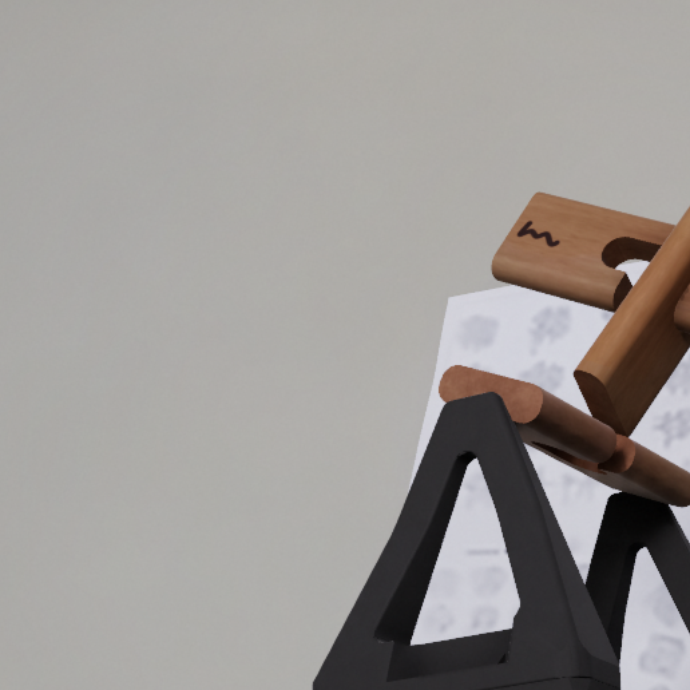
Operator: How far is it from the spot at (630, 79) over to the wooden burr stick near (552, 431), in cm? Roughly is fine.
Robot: Roughly 45 centimetres
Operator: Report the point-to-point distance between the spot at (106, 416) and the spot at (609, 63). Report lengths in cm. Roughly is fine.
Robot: Roughly 27 centimetres
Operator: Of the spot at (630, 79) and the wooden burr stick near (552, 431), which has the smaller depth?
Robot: The wooden burr stick near (552, 431)
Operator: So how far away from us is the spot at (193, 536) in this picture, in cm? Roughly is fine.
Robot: Roughly 87 centimetres
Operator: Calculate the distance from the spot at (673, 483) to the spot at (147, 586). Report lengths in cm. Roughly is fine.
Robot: Roughly 35 centimetres
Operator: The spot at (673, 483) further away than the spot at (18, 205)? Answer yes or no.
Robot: No
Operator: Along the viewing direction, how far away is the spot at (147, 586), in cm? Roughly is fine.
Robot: Roughly 86 centimetres
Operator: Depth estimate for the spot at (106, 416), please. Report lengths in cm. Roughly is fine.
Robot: Roughly 93 centimetres
